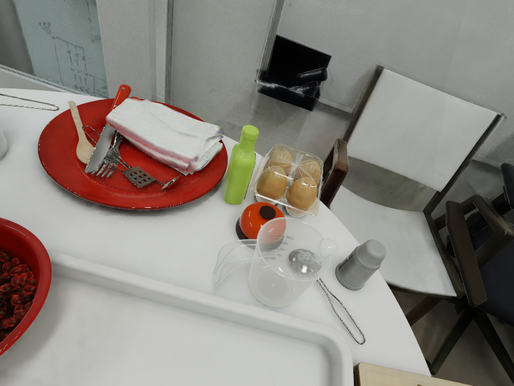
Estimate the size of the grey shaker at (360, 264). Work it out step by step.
Actual span ≈ 7.9 cm
Edge pixels: (341, 284), (382, 244)
Span in pixels = √((382 - 341)² + (284 - 244)²) = 57 px
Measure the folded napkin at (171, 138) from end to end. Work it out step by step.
Actual span ≈ 16.5 cm
Edge pixels: (107, 114), (215, 155)
Span in pixels = √((215 - 107)² + (155 - 114)²) = 116 px
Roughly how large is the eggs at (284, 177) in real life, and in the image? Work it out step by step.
Actual span ≈ 10.6 cm
Edge pixels: (257, 167), (320, 192)
Span in pixels = √((320 - 257)² + (192 - 167)²) = 68 px
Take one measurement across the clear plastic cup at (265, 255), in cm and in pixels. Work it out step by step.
Actual span ≈ 10.9 cm
Edge pixels: (228, 242), (321, 276)
Span in pixels = √((321 - 228)² + (276 - 242)²) = 99 px
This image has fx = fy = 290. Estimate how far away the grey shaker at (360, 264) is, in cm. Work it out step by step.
Distance from the camera = focal length · actual span / span in pixels = 290 · 7.9 / 57 = 40.2 cm
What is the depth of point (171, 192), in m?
0.408
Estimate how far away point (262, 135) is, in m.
1.287
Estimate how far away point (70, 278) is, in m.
0.303
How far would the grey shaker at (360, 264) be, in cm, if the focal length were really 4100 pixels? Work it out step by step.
Distance from the camera = focal length · actual span / span in pixels = 4100 · 7.9 / 57 = 568.2 cm
